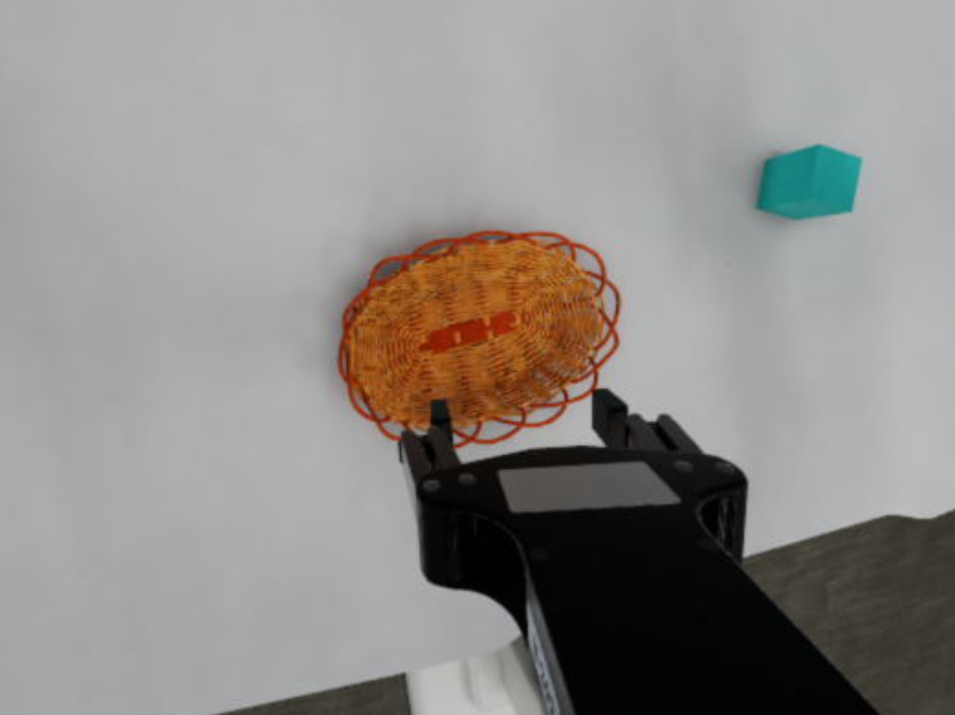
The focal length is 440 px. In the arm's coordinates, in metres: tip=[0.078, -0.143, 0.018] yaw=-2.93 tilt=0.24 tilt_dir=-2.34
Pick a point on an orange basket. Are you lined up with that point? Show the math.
Orange basket: at (444, 354)
Where the gripper would land: (450, 368)
Gap right in the picture ≈ -0.004 m
Gap up in the picture ≈ 0.010 m
Picture right, in the arm's axes = (cos(yaw), sin(yaw)) = (cos(-2.93), sin(-2.93)) = (-0.978, -0.210)
Picture up, in the arm's axes = (-sin(yaw), cos(yaw)) = (0.210, -0.978)
Move = gap right · picture right + gap up · picture up = -0.004 · (-0.978, -0.210) + 0.010 · (0.210, -0.978) = (0.006, -0.009) m
Target = tip + move = (0.078, -0.143) + (0.006, -0.009) = (0.084, -0.152) m
Length of the move = √(0.006² + (-0.009)²) = 0.011 m
Lined up (within 0.02 m)? 0.011 < 0.02, so yes
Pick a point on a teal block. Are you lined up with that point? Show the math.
Teal block: at (823, 184)
Where the gripper would land: (450, 368)
Gap right in the picture ≈ 0.269 m
Gap up in the picture ≈ 0.110 m
Picture right, in the arm's axes = (cos(yaw), sin(yaw)) = (cos(-2.93), sin(-2.93)) = (-0.978, -0.210)
Picture up, in the arm's axes = (-sin(yaw), cos(yaw)) = (0.210, -0.978)
Move = gap right · picture right + gap up · picture up = 0.269 · (-0.978, -0.210) + 0.110 · (0.210, -0.978) = (-0.240, -0.164) m
Target = tip + move = (0.078, -0.143) + (-0.240, -0.164) = (-0.162, -0.307) m
Length of the move = √((-0.240)² + (-0.164)²) = 0.291 m
Lined up (within 0.02 m)? 0.291 ≥ 0.02, so no
